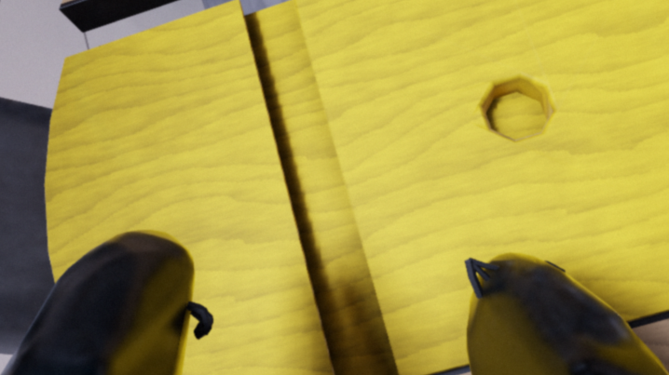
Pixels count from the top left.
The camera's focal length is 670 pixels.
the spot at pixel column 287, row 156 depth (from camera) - 143 mm.
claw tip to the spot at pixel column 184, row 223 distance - 55 mm.
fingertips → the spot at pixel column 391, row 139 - 50 mm.
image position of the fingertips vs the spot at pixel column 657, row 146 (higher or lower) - Lower.
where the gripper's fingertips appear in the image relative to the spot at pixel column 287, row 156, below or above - Below.
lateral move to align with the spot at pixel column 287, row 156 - 9 mm to the left.
